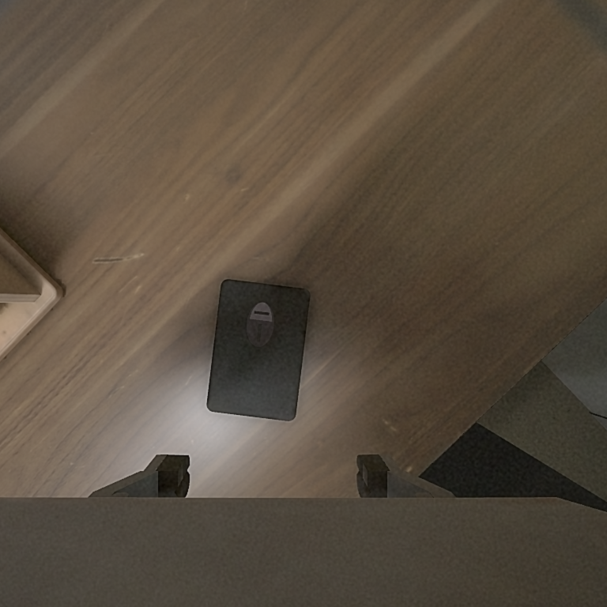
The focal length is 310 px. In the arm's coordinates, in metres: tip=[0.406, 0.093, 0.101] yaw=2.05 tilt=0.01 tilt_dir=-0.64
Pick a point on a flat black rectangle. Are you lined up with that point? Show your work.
Flat black rectangle: at (259, 324)
Spot straight below the gripper: (275, 408)
Error right in the picture ≈ -0.012 m
Error up in the picture ≈ 0.062 m
Picture right, in the arm's axes = (cos(yaw), sin(yaw)) = (cos(2.05), sin(2.05)) = (-0.461, 0.887)
Picture up, in the arm's axes = (-sin(yaw), cos(yaw)) = (-0.887, -0.461)
Move = error right * picture right + error up * picture up = -0.012 * (-0.461, 0.887) + 0.062 * (-0.887, -0.461) = (-0.049, -0.039) m
Goal = tip + move = (0.406, 0.093) + (-0.049, -0.039) = (0.357, 0.054) m
Distance to move = sqrt((-0.049)^2 + (-0.039)^2) = 0.063 m
Lined up (within 0.02 m)? 0.063 >= 0.02, so no
